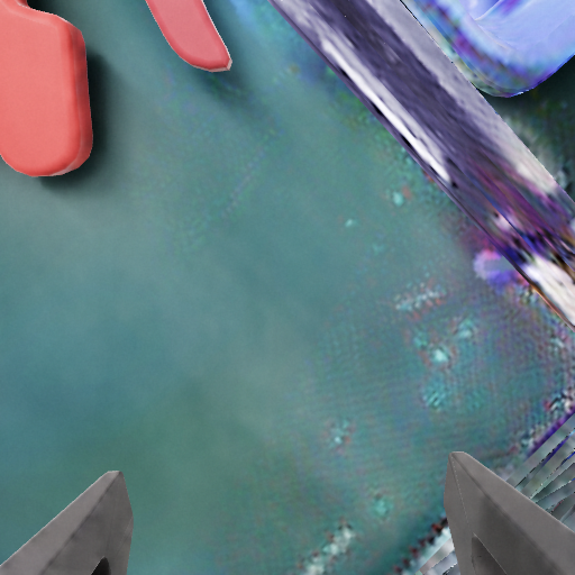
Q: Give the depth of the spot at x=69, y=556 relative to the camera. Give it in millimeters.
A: approximately 77 mm
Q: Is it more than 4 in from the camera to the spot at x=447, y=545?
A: yep
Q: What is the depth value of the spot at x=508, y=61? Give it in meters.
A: approximately 0.206 m
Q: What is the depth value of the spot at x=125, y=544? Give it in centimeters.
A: approximately 10.1 cm
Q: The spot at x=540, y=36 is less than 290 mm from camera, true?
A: yep
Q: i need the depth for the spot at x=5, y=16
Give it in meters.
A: approximately 0.184 m
